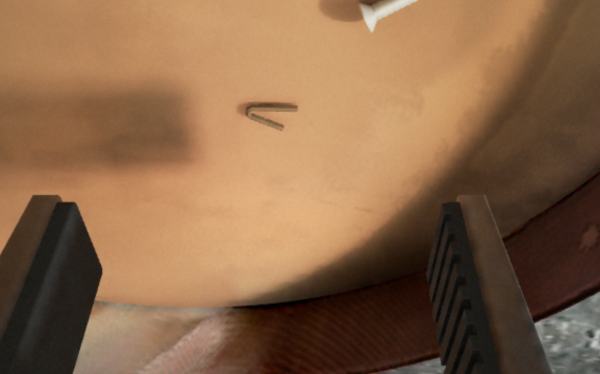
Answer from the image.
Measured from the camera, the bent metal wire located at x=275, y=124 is 0.134m away.
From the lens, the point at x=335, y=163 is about 0.145m away.
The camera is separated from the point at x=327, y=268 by 0.176m.
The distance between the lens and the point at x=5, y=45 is 0.122m.
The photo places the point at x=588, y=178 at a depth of 0.147m.
